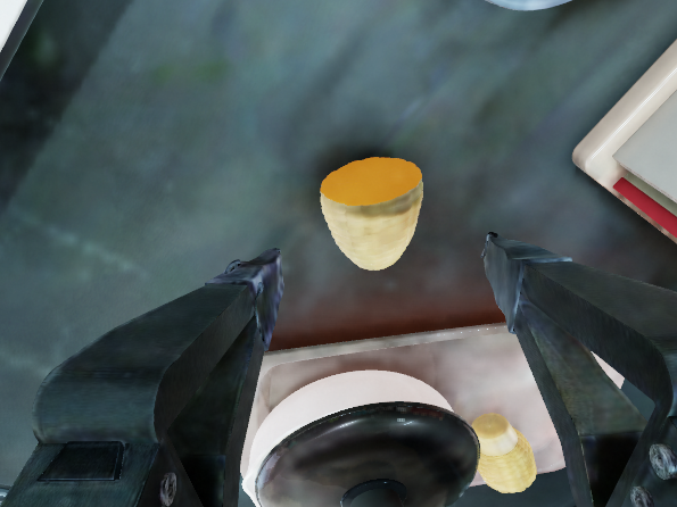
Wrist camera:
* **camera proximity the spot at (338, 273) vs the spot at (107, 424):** the spot at (107, 424)
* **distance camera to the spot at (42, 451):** 7.8 cm
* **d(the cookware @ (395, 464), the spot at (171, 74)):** 19.0 cm
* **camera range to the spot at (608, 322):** 8.4 cm
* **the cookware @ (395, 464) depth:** 22.5 cm
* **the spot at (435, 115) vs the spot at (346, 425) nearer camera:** the spot at (435, 115)
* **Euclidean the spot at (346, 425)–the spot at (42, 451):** 14.8 cm
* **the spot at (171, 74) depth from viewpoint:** 15.6 cm
